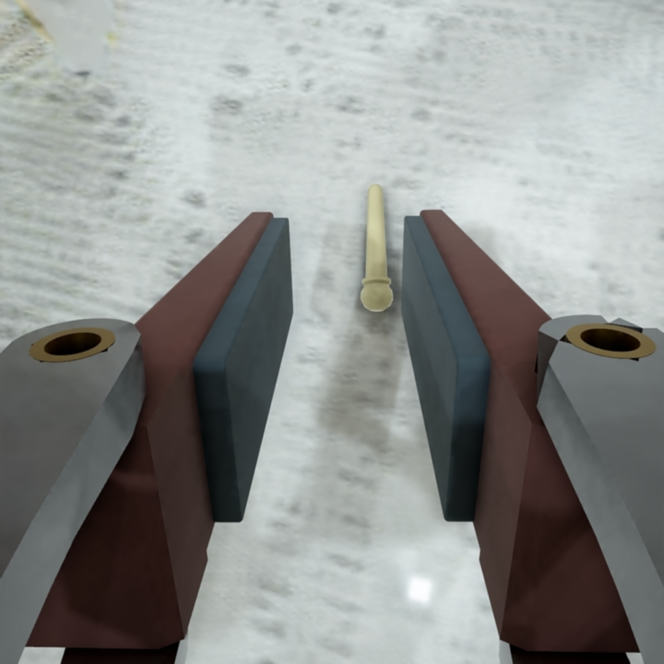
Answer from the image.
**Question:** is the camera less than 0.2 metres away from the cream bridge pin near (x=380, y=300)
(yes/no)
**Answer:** yes

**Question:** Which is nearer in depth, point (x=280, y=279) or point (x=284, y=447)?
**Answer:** point (x=280, y=279)

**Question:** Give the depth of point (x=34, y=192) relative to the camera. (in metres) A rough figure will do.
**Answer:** approx. 0.14 metres

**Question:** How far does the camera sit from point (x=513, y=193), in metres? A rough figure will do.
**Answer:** approx. 0.14 metres

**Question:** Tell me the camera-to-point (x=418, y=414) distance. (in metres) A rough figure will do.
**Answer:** approx. 0.13 metres

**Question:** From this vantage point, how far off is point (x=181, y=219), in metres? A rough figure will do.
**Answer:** approx. 0.14 metres

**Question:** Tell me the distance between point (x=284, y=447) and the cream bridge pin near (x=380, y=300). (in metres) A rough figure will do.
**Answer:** approx. 0.04 metres

